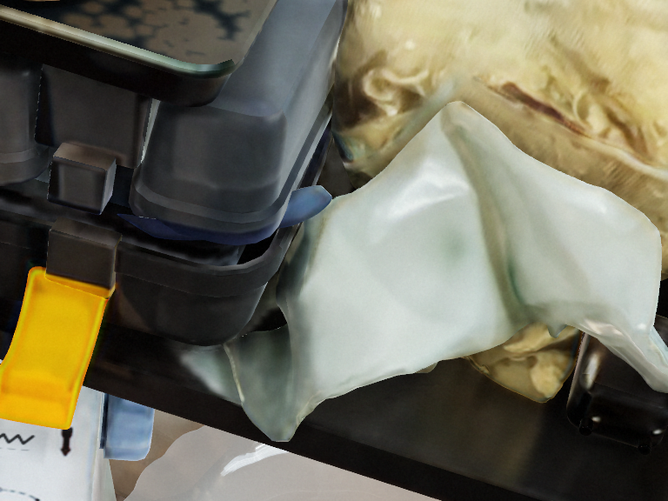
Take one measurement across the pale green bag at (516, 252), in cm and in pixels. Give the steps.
Actual size ≈ 12.8 cm
Edge pixels: (276, 283), (660, 234)
Size in pixels = sqrt((660 - 276)^2 + (283 - 234)^2) = 387 px
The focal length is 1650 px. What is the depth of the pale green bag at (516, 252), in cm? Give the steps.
Depth = focal length * actual size / size in pixels = 1650 * 12.8 / 387 = 54.6 cm
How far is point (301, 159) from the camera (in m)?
0.529
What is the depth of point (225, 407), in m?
0.545
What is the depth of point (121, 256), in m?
0.525
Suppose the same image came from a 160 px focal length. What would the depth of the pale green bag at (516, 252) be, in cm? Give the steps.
Depth = focal length * actual size / size in pixels = 160 * 12.8 / 387 = 5.3 cm
